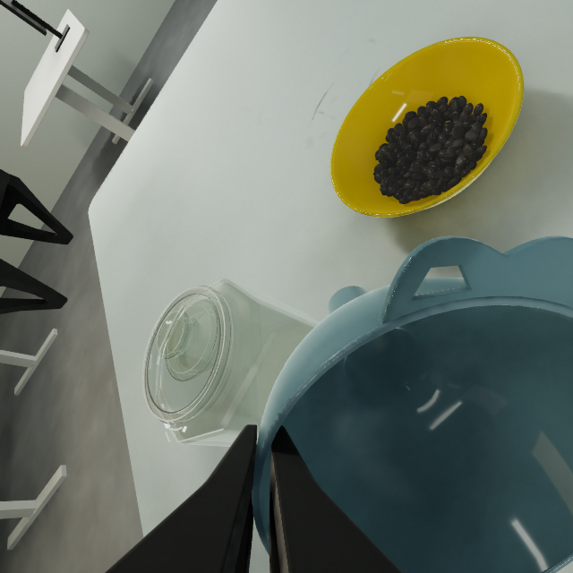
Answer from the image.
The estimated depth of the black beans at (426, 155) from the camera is 32 centimetres.
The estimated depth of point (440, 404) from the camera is 15 centimetres.
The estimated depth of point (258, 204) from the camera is 49 centimetres.
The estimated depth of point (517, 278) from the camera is 8 centimetres.
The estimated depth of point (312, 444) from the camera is 14 centimetres.
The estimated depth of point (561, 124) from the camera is 28 centimetres.
